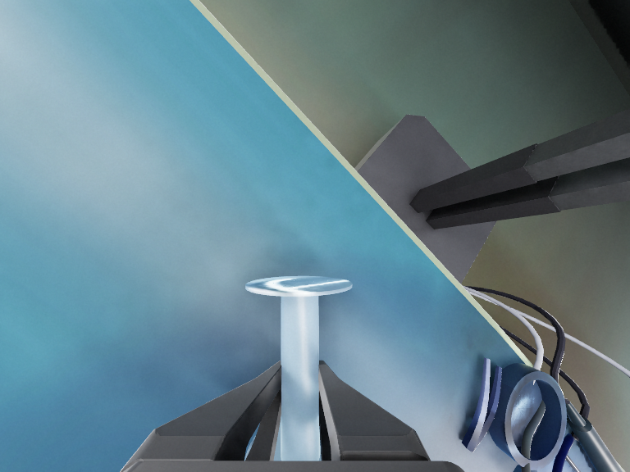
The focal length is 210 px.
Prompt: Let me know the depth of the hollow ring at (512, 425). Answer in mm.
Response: About 183 mm.

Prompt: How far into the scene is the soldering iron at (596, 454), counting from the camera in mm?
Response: About 193 mm.

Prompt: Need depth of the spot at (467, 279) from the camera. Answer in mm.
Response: About 1145 mm.

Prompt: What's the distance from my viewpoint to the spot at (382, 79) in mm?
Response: About 1105 mm.

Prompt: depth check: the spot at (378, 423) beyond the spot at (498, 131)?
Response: No.

